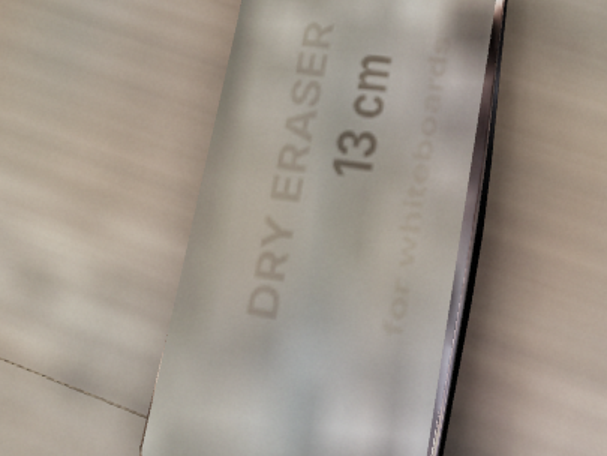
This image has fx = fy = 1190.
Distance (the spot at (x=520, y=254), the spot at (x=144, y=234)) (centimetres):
8
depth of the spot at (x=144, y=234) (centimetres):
27
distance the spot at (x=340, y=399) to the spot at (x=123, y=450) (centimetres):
6
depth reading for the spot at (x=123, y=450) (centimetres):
25
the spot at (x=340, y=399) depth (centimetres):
22
